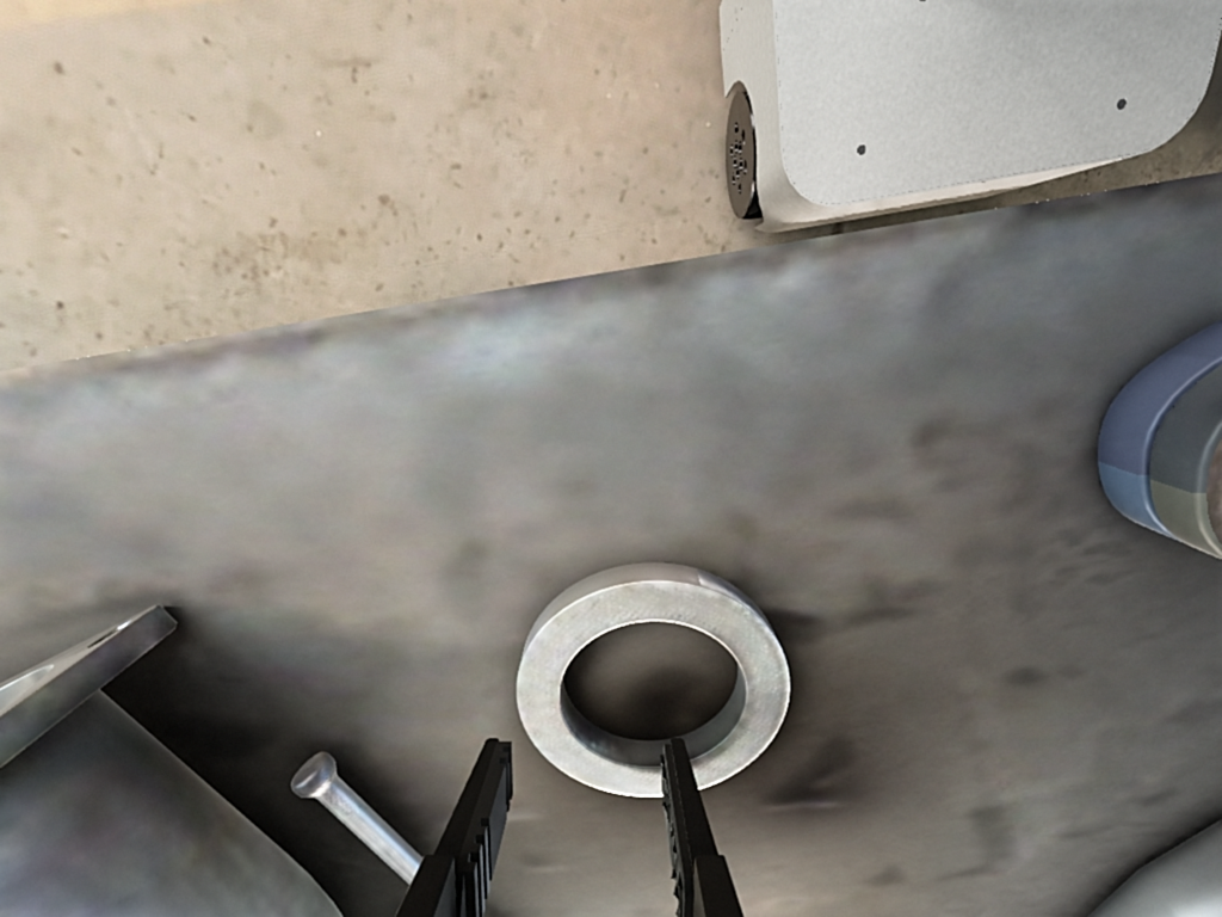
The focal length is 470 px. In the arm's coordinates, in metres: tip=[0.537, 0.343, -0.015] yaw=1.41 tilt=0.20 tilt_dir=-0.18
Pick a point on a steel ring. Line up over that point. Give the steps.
Steel ring: at (556, 742)
Where the gripper would land: (590, 677)
Gap right in the picture ≈ -0.011 m
Gap up in the picture ≈ -0.016 m
Picture right, in the arm's axes = (cos(yaw), sin(yaw)) = (cos(1.41), sin(1.41)) = (0.160, 0.987)
Picture up, in the arm's axes = (-sin(yaw), cos(yaw)) = (-0.987, 0.160)
Move = gap right · picture right + gap up · picture up = -0.011 · (0.160, 0.987) + (-0.016) · (-0.987, 0.160) = (0.014, -0.013) m
Target = tip + move = (0.537, 0.343) + (0.014, -0.013) = (0.551, 0.330) m
Length of the move = √(0.014² + (-0.013)²) = 0.019 m
Lined up already (within 0.02 m)? 0.019 < 0.02, so yes
